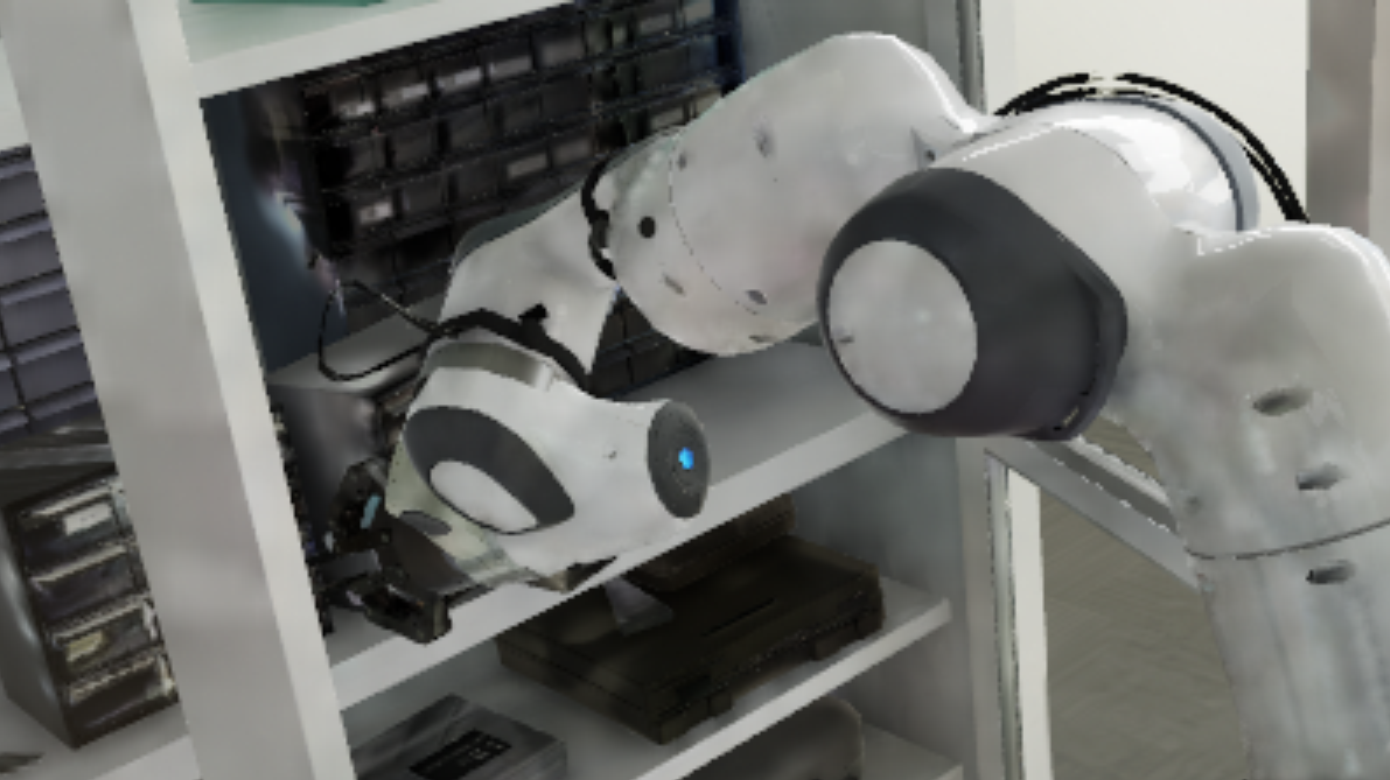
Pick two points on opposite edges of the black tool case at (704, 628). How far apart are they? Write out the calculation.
True size ~ 32.6 cm
Edge pixels: (566, 695), (853, 558)
Size in the image = sqrt((853 - 566)**2 + (695 - 558)**2) = 318 px
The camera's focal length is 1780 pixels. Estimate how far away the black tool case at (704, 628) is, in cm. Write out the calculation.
Depth = focal length * true size / size in the image = 1780 * 32.6 / 318 = 182.5 cm
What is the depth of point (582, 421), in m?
1.004
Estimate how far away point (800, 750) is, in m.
1.804
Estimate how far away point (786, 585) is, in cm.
176.5
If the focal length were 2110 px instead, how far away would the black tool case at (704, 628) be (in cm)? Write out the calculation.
Depth = focal length * true size / size in the image = 2110 * 32.6 / 318 = 216.3 cm
